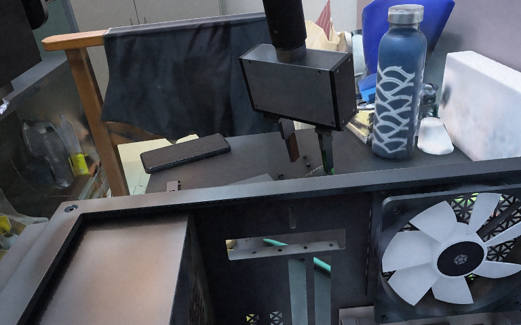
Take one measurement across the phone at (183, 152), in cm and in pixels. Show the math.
Real span ≈ 16.8 cm
Opposite edges: (142, 164), (227, 141)
Apparent span = sqrt((227 - 142)^2 + (164 - 141)^2) = 88 px
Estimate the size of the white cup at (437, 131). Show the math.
Real span ≈ 6.5 cm
Opposite edges: (434, 154), (439, 119)
Apparent span = sqrt((439 - 434)^2 + (154 - 119)^2) = 35 px
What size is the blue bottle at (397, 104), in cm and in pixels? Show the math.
Real span ≈ 22.3 cm
Opposite edges: (393, 160), (404, 24)
Apparent span = sqrt((404 - 393)^2 + (160 - 24)^2) = 136 px
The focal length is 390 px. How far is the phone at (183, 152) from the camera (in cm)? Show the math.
Depth = focal length * real span / apparent span = 390 * 16.8 / 88 = 74.5 cm
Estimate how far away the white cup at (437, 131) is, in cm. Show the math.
Depth = focal length * real span / apparent span = 390 * 6.5 / 35 = 72.4 cm
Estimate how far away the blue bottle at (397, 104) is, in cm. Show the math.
Depth = focal length * real span / apparent span = 390 * 22.3 / 136 = 63.9 cm
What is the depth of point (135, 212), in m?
0.263
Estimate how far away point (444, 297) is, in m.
0.319
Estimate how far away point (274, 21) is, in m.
0.439
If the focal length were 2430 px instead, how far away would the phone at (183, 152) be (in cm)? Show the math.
Depth = focal length * real span / apparent span = 2430 * 16.8 / 88 = 463.9 cm
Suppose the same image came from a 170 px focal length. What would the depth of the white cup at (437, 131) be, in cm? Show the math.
Depth = focal length * real span / apparent span = 170 * 6.5 / 35 = 31.6 cm
